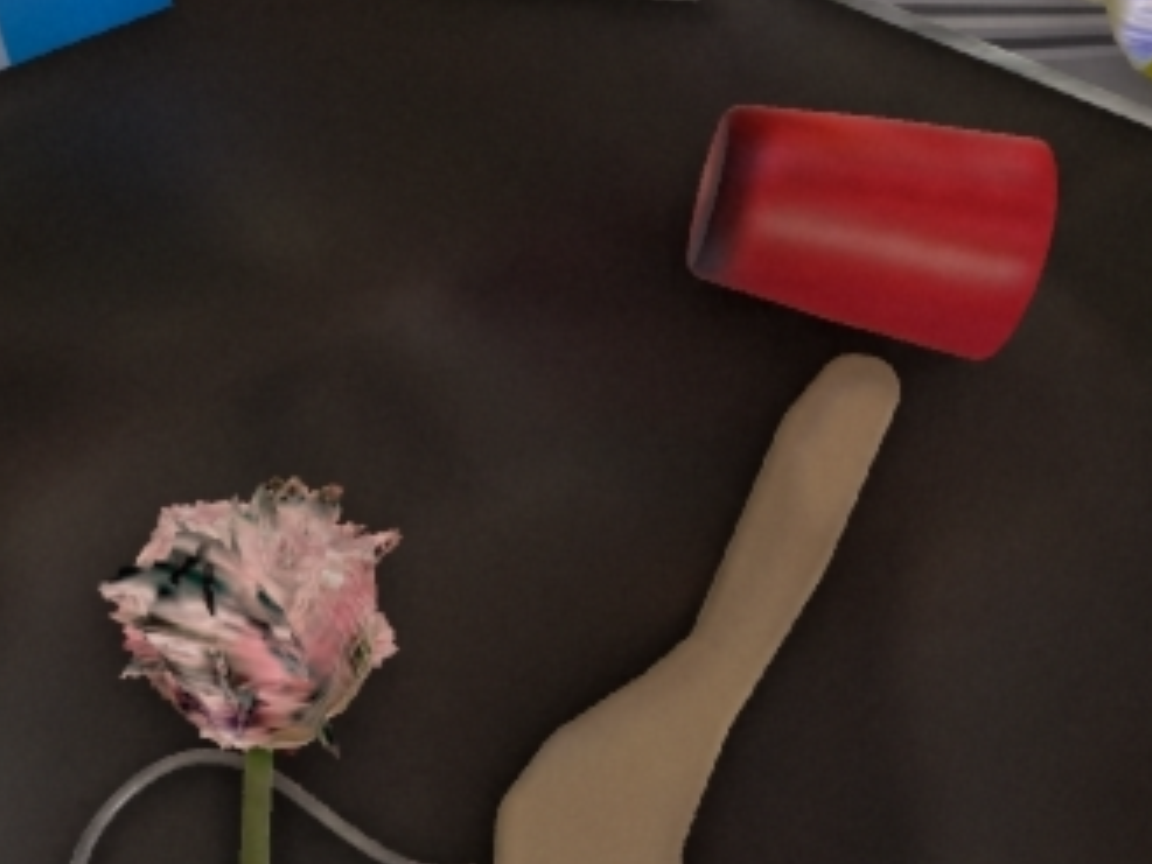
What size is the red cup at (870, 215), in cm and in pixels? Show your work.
Real size ≈ 10.4 cm
Opposite edges: (704, 174), (1043, 258)
Size in the image = √((1043 - 704)² + (258 - 174)²) = 349 px
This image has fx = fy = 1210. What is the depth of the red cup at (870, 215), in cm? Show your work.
Depth = focal length · real size / size in the image = 1210 · 10.4 / 349 = 36.1 cm
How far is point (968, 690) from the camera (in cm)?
35.2
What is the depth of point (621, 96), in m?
0.466
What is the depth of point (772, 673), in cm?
34.3
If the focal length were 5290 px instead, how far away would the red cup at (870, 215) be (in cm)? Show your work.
Depth = focal length · real size / size in the image = 5290 · 10.4 / 349 = 157.6 cm
